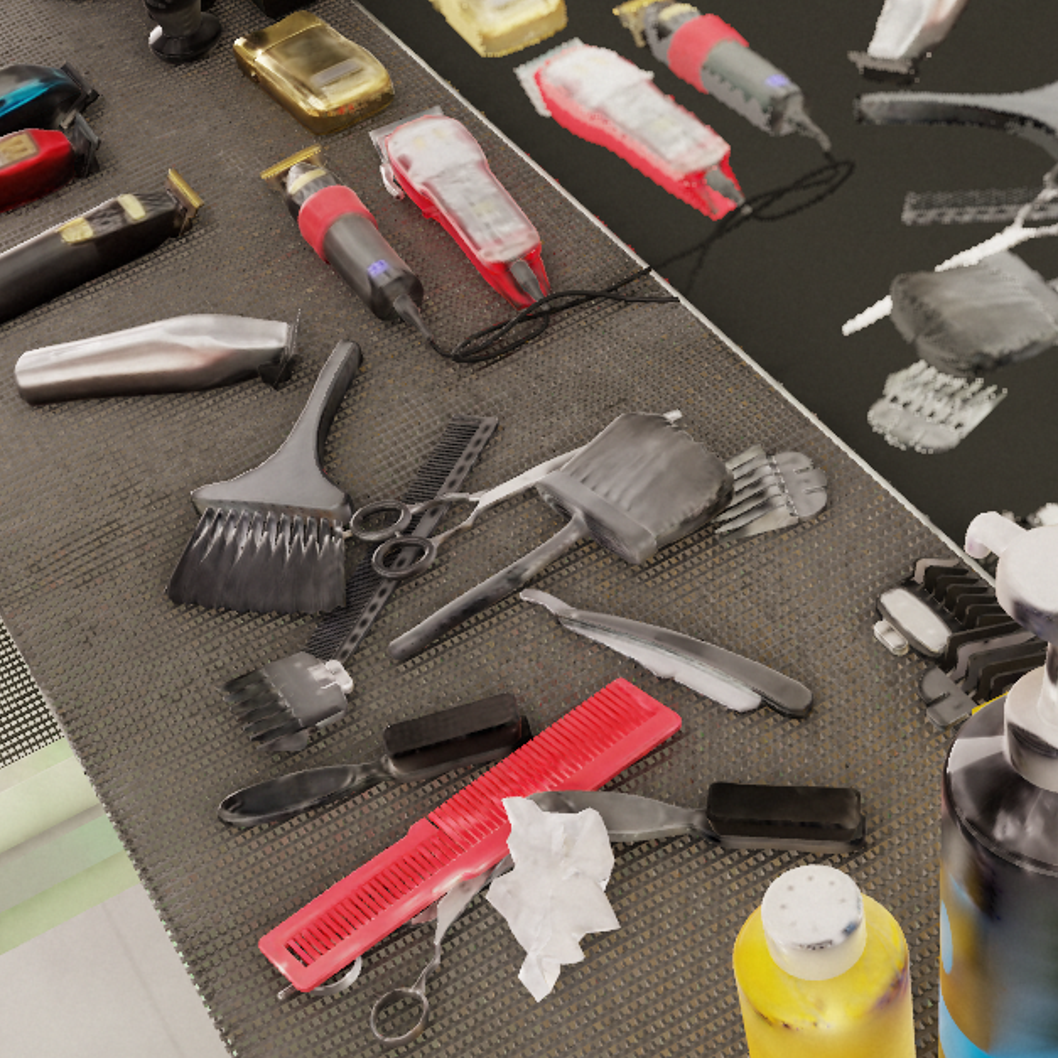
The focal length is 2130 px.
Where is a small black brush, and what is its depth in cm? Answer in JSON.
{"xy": [738, 805], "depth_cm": 87.2}
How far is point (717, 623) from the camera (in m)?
0.976
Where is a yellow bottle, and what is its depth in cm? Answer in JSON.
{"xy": [798, 1055], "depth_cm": 70.5}
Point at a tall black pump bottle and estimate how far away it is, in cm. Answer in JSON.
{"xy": [1023, 981], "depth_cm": 62.9}
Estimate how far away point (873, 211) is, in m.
0.901
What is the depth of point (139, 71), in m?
1.404
